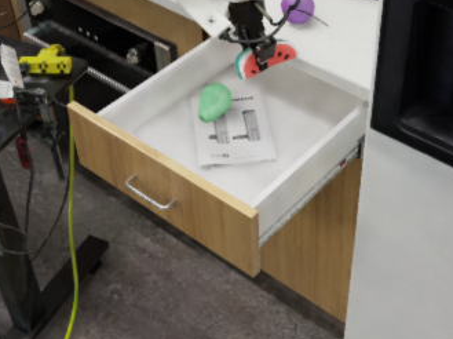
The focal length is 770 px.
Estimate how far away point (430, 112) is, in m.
1.153
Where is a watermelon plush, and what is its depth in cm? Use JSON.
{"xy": [244, 58], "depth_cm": 138.5}
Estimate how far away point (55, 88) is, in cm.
163.3
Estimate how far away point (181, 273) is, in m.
2.181
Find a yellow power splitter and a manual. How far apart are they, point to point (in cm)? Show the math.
Yellow power splitter: pixel (53, 64), depth ≈ 163.8 cm
Manual: pixel (237, 135), depth ≈ 153.6 cm
Offset across the image ≈ 42.4 cm
Depth offset = 163.8 − 153.6 = 10.2 cm
Distance = √(offset across the image² + depth offset²) = √(42.4² + 10.2²) = 43.6 cm
